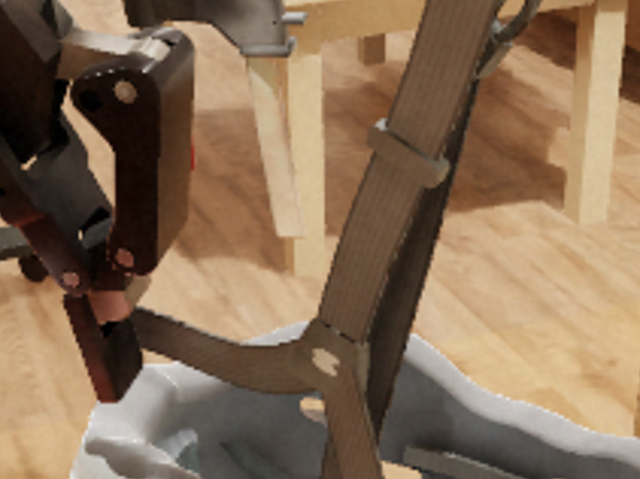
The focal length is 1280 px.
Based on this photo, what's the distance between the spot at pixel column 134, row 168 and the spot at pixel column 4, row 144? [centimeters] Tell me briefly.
Straight line: 3.6 cm.

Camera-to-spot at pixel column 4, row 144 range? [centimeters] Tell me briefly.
Roughly 32.1 cm.

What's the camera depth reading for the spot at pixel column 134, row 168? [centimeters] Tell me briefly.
Estimated at 31.4 cm.

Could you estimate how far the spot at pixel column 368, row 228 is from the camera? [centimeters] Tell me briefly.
The depth is 31.3 cm.

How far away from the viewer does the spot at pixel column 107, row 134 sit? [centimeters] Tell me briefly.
The depth is 31.0 cm.

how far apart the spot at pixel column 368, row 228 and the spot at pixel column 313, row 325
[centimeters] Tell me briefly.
I get 3.3 cm.

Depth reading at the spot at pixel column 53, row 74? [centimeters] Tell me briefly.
31.5 cm from the camera.

